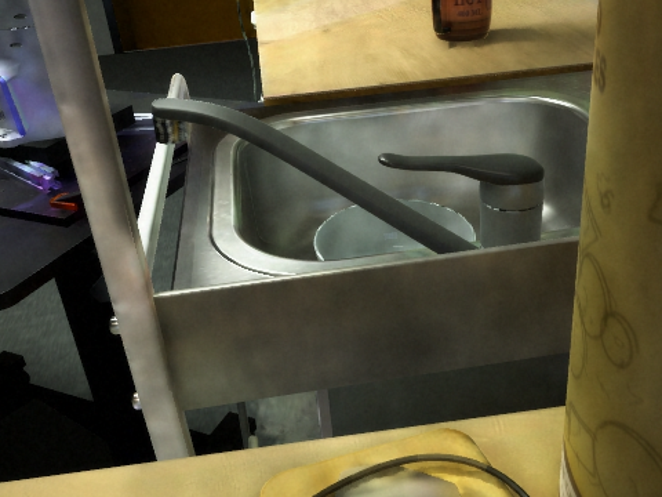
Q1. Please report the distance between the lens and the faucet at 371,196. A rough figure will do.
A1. About 53 centimeters

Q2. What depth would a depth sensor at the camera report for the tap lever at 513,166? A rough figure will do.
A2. About 48 centimeters

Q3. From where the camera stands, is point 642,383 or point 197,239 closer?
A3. Point 642,383

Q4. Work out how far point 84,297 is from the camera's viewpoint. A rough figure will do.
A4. About 113 centimeters

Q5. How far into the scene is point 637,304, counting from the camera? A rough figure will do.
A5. About 23 centimeters

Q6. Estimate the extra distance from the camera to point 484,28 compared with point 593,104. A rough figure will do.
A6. About 90 centimeters

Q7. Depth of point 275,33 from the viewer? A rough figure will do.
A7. About 129 centimeters

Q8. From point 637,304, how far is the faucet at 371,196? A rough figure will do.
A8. About 31 centimeters

